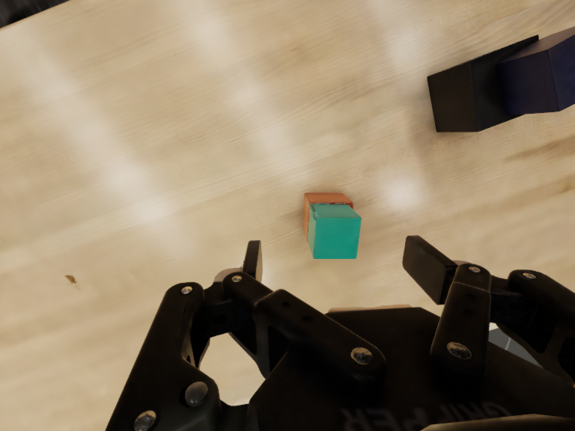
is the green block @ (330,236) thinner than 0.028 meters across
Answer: no
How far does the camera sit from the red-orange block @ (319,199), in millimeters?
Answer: 301
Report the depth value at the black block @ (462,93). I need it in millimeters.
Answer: 260
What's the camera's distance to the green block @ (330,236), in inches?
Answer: 10.0
